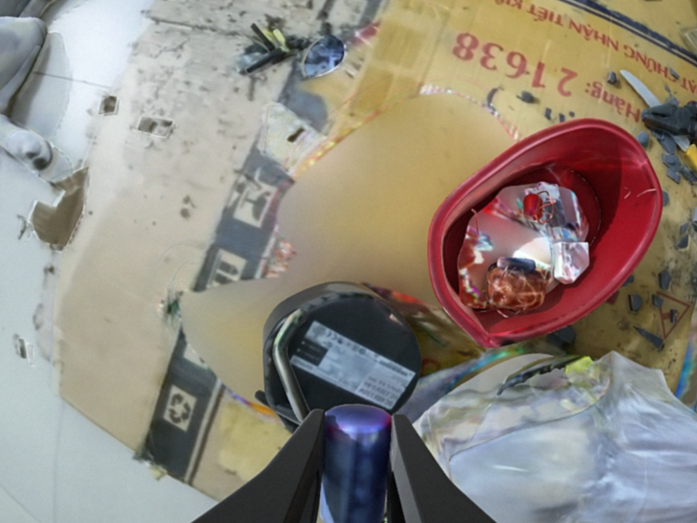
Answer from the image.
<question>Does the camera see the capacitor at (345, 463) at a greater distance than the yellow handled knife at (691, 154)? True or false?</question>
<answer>false</answer>
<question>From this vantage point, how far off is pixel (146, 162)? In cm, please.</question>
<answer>40.2 centimeters</answer>
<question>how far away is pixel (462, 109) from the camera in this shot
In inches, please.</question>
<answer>14.0 inches</answer>
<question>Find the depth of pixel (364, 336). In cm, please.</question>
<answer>29.0 centimeters</answer>
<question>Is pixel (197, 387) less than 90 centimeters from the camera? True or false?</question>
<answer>true</answer>
